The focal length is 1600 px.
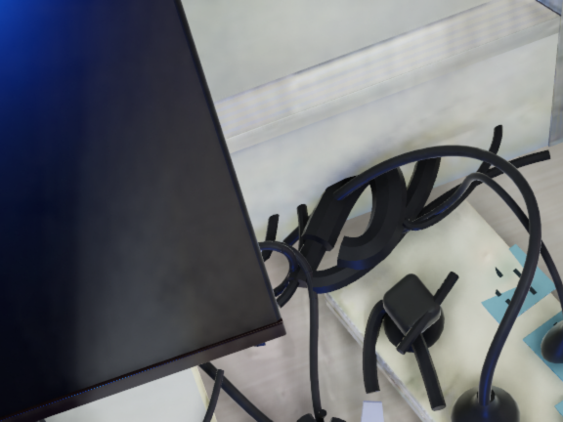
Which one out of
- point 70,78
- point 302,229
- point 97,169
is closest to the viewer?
point 70,78

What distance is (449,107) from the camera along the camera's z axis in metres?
0.87

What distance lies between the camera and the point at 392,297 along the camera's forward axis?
2.840ft

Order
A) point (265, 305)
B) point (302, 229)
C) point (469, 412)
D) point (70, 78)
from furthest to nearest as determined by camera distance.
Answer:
1. point (302, 229)
2. point (469, 412)
3. point (265, 305)
4. point (70, 78)

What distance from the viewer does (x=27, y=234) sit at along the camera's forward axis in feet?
2.01

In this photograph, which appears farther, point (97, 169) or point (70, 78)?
point (97, 169)

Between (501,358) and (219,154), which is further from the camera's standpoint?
(501,358)

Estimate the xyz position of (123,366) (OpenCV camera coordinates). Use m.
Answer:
(-0.073, 0.073, 0.745)

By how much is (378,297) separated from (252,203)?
0.09 meters

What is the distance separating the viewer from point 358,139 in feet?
2.85

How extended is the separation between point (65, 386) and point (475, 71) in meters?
0.28

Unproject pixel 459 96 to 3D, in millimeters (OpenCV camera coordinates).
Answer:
(97, -62, 865)

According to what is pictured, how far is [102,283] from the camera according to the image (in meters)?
0.67

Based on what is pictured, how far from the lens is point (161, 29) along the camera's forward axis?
0.53 meters

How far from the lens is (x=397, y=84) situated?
826 millimetres

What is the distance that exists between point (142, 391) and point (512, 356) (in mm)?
203

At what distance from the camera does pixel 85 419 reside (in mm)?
852

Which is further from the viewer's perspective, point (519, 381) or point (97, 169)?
point (519, 381)

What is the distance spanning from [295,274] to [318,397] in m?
0.07

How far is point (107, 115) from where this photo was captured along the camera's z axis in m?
0.56

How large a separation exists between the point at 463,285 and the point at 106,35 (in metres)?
0.42

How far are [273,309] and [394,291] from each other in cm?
14.1

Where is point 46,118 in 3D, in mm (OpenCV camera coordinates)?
(-81, -32, 550)
